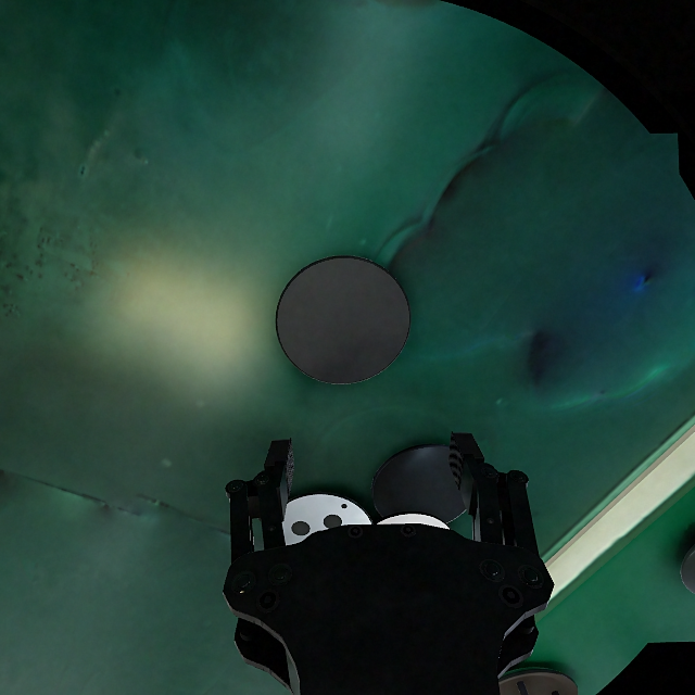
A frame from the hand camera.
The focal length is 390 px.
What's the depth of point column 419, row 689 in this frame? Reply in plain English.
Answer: Its depth is about 8.5 cm.
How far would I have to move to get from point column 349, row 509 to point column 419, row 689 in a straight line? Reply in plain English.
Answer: roughly 14.1 cm
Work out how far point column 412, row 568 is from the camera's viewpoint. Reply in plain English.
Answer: 11.0 cm from the camera.
